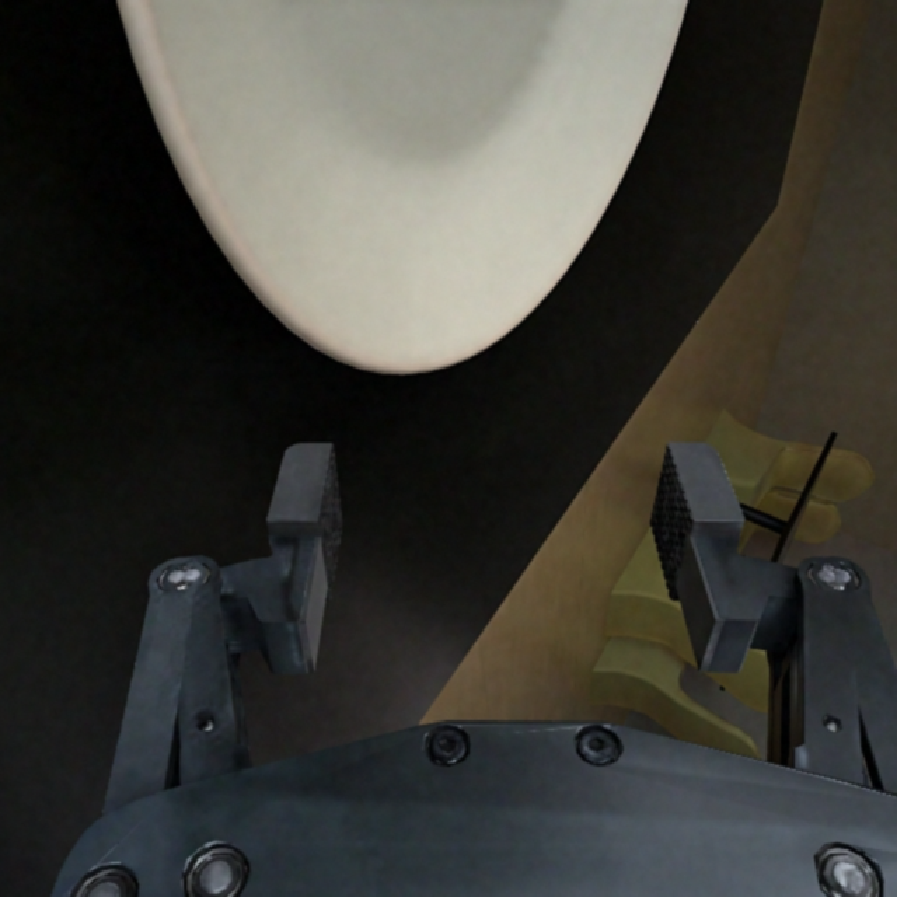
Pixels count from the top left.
Prompt: What is the Euclidean distance from the gripper fingertips to the point at (586, 107)?
Response: Close to 11.9cm.

Prompt: What is the Euclidean distance from the gripper fingertips to the point at (670, 233)?
Response: Close to 24.8cm.

Prompt: What is the Euclidean distance from the gripper fingertips to the point at (394, 328)?
Response: Close to 4.3cm.

